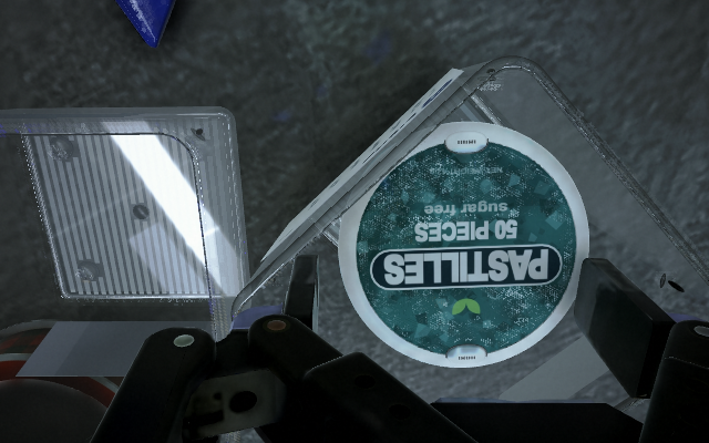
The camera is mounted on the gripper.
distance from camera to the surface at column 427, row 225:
165 mm.
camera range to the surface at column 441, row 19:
187 mm.
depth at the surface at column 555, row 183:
163 mm.
